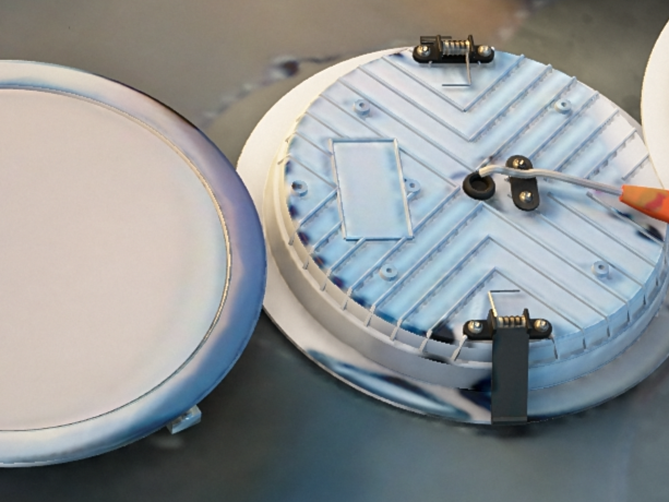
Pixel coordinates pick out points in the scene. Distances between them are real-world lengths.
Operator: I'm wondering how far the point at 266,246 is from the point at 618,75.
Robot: 0.172m
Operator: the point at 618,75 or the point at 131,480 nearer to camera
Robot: the point at 131,480
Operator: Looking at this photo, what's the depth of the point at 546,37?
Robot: 0.980m
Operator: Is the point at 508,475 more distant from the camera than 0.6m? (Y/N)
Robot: Y
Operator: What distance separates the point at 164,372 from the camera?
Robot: 0.818m
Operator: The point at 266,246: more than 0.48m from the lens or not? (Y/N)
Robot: Y
